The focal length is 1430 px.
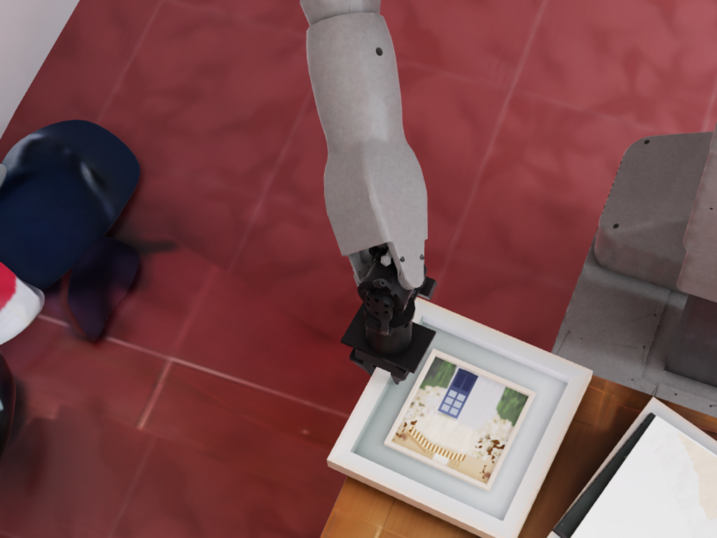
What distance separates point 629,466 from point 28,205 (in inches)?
59.04

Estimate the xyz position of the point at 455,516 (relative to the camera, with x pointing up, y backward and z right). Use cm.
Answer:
(-30.6, -177.5, 12.0)

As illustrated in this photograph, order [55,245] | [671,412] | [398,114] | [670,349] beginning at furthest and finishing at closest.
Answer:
1. [55,245]
2. [670,349]
3. [671,412]
4. [398,114]

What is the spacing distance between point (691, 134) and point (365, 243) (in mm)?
980

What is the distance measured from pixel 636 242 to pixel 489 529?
31.96 inches

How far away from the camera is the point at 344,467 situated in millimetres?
1814

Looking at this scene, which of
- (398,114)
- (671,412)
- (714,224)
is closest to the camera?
(398,114)

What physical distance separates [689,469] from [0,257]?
5.052 feet

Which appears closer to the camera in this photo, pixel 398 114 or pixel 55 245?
pixel 398 114

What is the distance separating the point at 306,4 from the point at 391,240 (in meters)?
0.30

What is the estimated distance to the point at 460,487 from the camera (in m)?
1.81

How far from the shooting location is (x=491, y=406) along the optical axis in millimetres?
1860

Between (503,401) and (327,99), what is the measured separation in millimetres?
468

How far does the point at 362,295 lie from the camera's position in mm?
1702

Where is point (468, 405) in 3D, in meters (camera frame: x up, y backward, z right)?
(-0.178, -1.862, 0.143)

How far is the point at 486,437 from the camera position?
184.1 cm

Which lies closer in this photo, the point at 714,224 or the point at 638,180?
the point at 714,224

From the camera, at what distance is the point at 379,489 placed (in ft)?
5.97

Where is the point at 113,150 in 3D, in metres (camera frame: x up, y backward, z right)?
(0.242, -2.922, -0.498)

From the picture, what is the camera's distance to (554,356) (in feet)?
6.13

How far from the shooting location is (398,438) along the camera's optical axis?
1.85 m

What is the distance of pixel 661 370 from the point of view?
2.44 metres

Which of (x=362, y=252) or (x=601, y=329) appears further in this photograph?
(x=601, y=329)
